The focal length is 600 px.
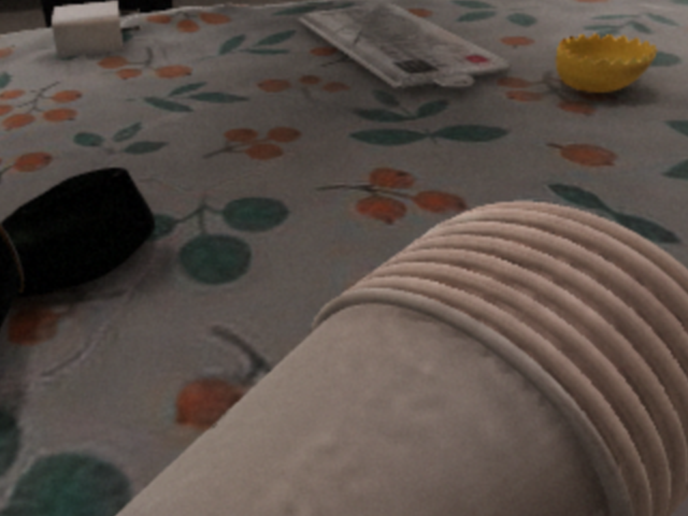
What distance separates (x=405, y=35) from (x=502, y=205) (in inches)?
14.64

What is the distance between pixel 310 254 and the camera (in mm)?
255

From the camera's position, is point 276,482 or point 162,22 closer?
point 276,482

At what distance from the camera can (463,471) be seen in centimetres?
9.4

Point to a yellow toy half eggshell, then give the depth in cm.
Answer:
[590,61], 39.6 cm

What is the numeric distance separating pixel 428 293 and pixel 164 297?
13.5 centimetres

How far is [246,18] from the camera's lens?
21.46 inches

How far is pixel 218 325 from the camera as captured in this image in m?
0.21

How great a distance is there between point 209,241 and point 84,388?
9.5cm

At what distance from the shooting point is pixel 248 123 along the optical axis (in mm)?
364

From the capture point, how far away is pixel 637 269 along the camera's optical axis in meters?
0.12

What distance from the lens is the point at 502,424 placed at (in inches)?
3.91

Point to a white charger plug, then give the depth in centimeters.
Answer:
(82, 22), 44.0 centimeters

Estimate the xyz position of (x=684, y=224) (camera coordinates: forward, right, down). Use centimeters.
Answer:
(29.5, 12.7, -0.9)

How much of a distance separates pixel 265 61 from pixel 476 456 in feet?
1.34

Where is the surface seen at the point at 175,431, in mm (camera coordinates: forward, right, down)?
(170, -51, 52)

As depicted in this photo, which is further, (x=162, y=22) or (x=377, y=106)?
(x=162, y=22)

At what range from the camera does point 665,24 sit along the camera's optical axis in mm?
536
